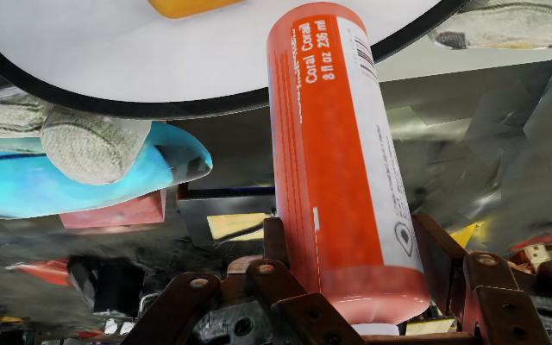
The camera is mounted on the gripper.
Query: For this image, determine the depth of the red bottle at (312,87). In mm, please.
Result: 170 mm
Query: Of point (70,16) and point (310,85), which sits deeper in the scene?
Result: Point (70,16)
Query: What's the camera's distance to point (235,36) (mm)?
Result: 611 mm
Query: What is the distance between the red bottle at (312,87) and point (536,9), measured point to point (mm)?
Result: 612 mm
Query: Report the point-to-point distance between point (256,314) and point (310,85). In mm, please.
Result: 94 mm
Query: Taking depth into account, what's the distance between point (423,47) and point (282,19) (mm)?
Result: 942 mm
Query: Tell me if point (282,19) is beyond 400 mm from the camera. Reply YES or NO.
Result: NO
